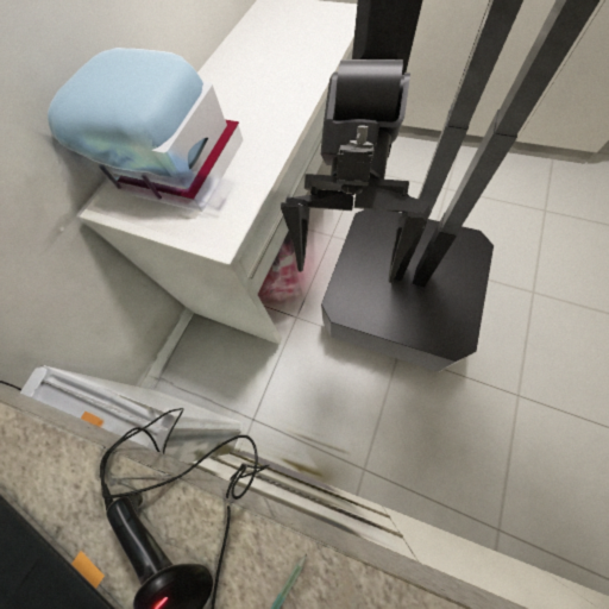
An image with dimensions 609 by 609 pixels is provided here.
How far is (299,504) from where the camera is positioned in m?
0.560

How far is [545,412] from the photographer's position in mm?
1240

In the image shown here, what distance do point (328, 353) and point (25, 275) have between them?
1.094m

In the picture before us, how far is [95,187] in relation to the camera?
0.880 metres

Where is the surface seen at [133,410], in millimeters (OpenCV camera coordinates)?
(-431, 269, 761)

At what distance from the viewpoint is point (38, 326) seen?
85.9cm

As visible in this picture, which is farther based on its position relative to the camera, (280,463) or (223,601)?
(280,463)

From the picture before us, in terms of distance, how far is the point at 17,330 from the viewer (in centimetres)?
81.0

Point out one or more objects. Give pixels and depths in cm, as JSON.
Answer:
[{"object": "drawer", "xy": [351, 509], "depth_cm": 66.9}, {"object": "cream panel", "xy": [590, 594], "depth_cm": 68.4}, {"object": "scanner cable", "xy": [102, 472], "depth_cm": 42.4}, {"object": "teal pen", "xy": [284, 590], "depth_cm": 37.2}, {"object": "black barcode scanner", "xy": [161, 589], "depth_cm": 33.4}]

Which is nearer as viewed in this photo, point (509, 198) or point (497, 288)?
point (497, 288)

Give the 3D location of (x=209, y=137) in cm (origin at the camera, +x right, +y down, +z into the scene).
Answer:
(-25.5, -45.0, 81.1)

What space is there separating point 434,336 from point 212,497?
96.5 cm

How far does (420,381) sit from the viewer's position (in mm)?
1330

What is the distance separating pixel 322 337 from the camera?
56.96 inches

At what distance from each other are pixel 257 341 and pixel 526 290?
1.318 meters

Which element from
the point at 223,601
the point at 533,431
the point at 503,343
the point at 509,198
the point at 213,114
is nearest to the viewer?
the point at 223,601

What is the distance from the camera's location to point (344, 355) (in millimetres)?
1404

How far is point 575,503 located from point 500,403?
0.396 meters
